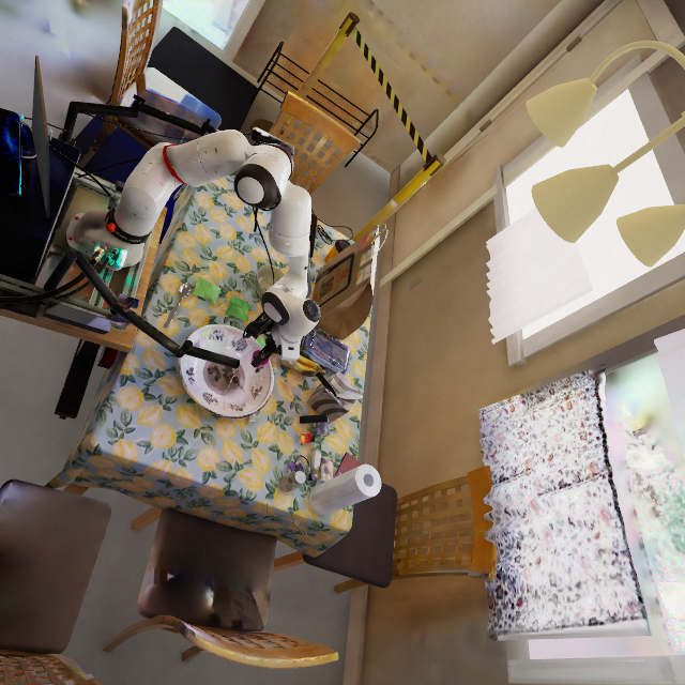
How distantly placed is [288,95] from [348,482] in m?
1.819

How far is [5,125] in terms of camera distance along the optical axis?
4.744 feet

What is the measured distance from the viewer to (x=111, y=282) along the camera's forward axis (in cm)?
167.9

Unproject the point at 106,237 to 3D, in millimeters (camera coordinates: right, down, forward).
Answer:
(-694, -310, 1575)

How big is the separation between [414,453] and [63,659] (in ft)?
5.736

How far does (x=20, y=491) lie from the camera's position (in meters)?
1.563

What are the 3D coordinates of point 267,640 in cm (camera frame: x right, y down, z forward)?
(-21.8, 86.3, 155.0)

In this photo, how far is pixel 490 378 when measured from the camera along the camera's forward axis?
245.3 centimetres

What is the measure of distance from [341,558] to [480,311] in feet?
4.533

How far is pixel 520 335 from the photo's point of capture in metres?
2.377

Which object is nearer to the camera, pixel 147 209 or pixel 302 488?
pixel 147 209

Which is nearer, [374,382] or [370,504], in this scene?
[370,504]

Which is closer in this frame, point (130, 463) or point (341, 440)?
point (130, 463)

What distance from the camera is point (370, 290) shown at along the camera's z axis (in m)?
1.983

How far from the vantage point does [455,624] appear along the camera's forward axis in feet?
6.661

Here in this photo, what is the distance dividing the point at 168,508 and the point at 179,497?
0.378 feet

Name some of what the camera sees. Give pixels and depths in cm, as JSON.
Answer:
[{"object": "brown paper bag", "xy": [341, 297], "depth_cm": 205.4}, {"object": "chair", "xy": [216, 605], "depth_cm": 172.4}]

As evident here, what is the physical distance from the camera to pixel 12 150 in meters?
1.424
